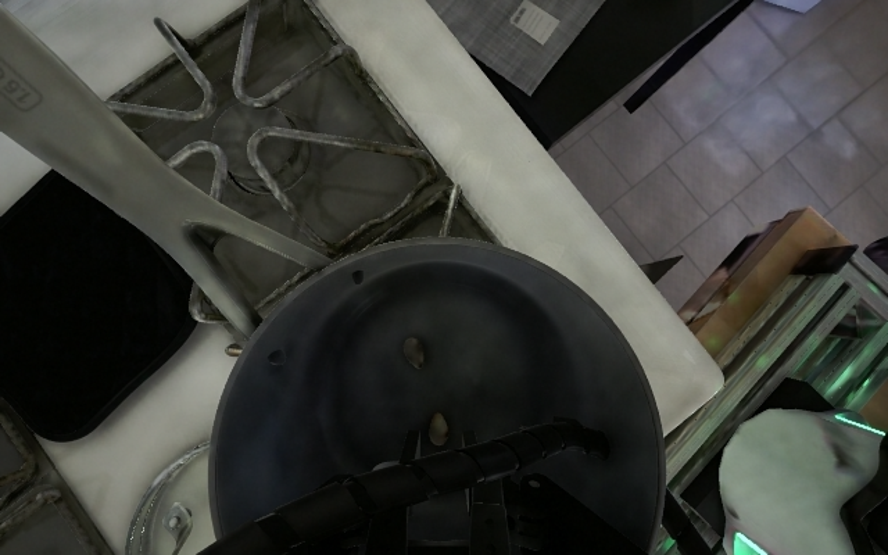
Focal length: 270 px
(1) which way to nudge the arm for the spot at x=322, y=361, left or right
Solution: left
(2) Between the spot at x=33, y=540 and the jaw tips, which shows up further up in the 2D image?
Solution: the jaw tips
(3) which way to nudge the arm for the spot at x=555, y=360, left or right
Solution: right
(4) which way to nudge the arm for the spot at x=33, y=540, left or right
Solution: left
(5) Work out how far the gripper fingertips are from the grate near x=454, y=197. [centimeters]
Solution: 16.0 centimeters
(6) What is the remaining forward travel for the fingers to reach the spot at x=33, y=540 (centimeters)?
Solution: 8.0 centimeters
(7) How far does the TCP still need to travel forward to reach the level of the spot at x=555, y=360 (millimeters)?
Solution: 13 millimeters
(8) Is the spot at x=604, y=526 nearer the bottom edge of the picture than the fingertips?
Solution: yes
